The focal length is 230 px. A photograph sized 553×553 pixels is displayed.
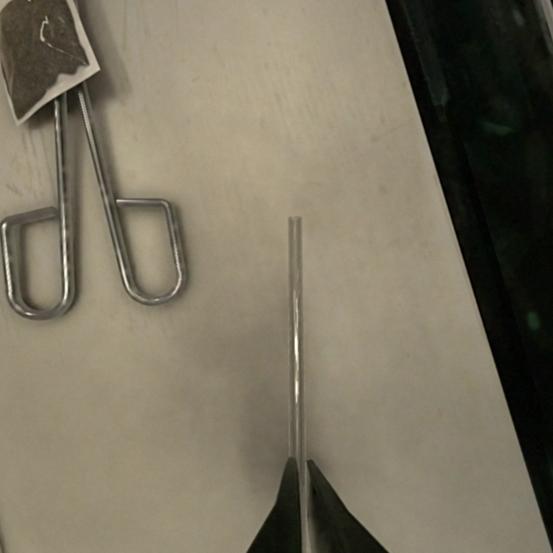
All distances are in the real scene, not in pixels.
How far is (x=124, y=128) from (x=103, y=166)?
2.5 cm

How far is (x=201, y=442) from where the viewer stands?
11.0 centimetres

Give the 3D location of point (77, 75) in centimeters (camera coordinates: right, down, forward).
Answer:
(-8.4, -8.5, 9.1)

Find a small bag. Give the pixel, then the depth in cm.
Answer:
[35, 28], 8.7 cm

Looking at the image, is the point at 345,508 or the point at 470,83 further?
the point at 470,83

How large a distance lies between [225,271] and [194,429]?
2.94 inches

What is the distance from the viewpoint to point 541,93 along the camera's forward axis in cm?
10.0

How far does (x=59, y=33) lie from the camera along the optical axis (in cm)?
8.7

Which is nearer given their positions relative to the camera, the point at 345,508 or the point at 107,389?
the point at 345,508

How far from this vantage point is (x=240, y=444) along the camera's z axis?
0.360ft

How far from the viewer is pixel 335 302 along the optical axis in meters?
0.108

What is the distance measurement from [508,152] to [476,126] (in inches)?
0.76

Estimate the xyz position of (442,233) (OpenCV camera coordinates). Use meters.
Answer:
(0.081, -0.022, 0.108)

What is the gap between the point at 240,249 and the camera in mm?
108

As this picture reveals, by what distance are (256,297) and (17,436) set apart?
5.03 inches

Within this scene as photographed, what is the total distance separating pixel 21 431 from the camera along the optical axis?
0.361ft

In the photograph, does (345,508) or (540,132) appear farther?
(540,132)

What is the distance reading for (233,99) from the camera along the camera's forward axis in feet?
0.351
